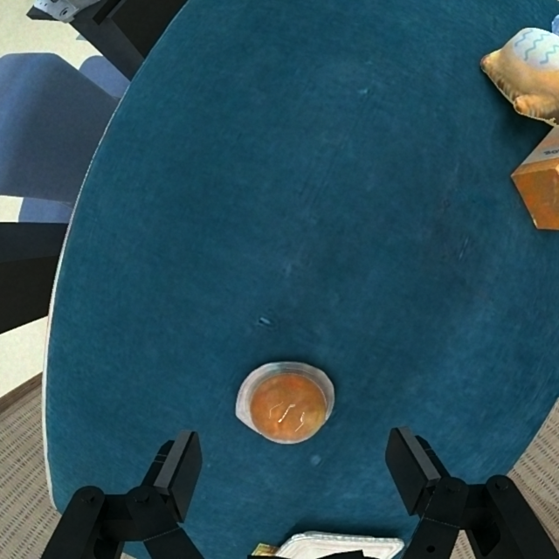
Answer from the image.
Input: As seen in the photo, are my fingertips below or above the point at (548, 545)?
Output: above
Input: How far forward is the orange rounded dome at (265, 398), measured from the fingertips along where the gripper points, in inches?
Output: ~4 in
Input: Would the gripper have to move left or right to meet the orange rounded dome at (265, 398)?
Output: left
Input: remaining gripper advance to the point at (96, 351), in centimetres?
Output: ~14 cm
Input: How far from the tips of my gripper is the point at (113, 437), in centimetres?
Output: ~30 cm
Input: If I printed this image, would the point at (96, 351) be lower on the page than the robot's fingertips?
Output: no
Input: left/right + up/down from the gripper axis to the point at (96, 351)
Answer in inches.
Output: 8 in to the left / 1 in down
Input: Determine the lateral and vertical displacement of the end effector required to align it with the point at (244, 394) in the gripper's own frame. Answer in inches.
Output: 2 in to the left / 2 in down
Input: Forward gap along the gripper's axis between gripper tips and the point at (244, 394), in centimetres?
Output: ~13 cm
